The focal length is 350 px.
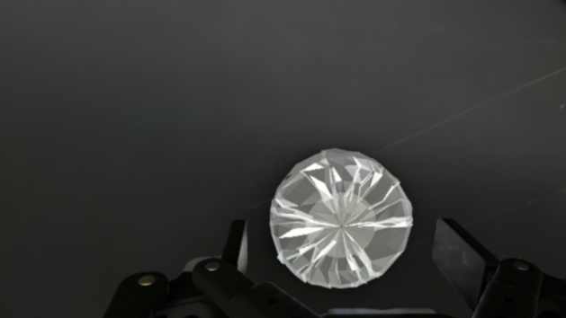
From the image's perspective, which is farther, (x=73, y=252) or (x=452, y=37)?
(x=73, y=252)

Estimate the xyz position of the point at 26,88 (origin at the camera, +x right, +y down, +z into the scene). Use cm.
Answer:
(-12.4, -3.4, 17.4)

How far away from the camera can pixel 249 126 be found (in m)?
0.180

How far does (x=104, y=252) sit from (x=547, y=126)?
0.805 feet

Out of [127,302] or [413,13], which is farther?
[413,13]

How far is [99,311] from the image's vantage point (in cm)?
20.3

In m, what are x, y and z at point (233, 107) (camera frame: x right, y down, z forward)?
(-0.025, -0.026, 0.177)

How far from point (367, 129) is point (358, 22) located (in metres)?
0.052

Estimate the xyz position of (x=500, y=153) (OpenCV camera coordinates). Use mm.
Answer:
(115, -3, 185)

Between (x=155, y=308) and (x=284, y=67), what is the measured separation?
0.396 ft

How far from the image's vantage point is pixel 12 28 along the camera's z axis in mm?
168

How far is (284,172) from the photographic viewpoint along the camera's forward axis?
0.185m

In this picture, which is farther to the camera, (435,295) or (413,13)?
(435,295)

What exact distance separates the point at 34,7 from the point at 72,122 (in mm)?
53

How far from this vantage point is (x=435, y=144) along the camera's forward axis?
0.602 feet

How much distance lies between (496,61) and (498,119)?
0.029 m

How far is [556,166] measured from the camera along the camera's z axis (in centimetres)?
18.7

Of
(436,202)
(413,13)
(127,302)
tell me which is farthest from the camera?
(436,202)

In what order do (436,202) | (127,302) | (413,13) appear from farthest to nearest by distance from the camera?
(436,202) > (413,13) > (127,302)

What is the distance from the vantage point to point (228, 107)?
177 mm

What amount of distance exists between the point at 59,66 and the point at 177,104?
5.7 cm

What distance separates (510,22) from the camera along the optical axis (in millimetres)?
171

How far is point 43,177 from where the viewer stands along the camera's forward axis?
0.603 feet
